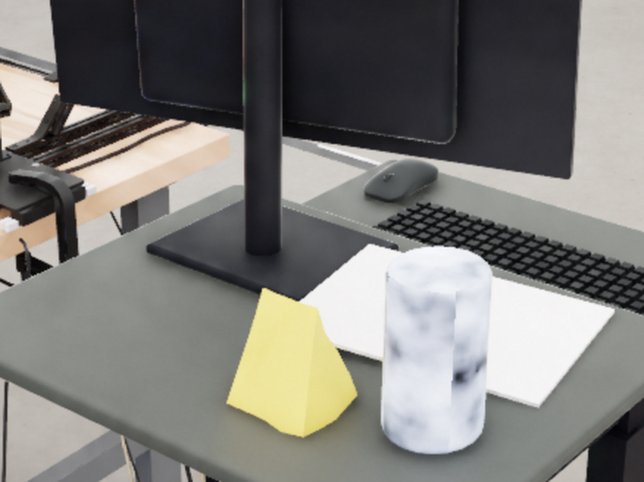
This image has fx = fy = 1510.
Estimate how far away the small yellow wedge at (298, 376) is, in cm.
140.1
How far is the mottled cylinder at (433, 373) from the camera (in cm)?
129.8
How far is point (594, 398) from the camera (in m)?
1.394
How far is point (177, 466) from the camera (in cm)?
258.1
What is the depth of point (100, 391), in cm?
139.9
